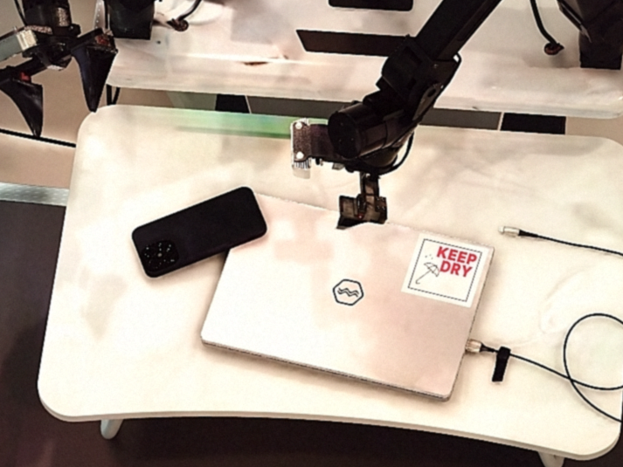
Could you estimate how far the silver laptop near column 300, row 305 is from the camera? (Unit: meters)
Approximately 4.43 meters.

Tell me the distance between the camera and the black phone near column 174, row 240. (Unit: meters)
The camera is 4.49 meters from the black phone near column 174, row 240.

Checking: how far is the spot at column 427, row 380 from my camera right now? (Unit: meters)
Around 4.37 meters.

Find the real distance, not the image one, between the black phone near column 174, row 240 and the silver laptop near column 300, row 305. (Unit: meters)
My estimate is 0.19 meters.

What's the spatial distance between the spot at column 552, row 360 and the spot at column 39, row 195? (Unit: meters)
About 0.79 meters.

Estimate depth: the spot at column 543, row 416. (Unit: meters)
It's 4.36 meters away.

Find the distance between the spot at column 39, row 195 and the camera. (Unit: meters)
Around 4.77 meters.

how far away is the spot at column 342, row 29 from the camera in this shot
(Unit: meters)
Approximately 4.59 meters.

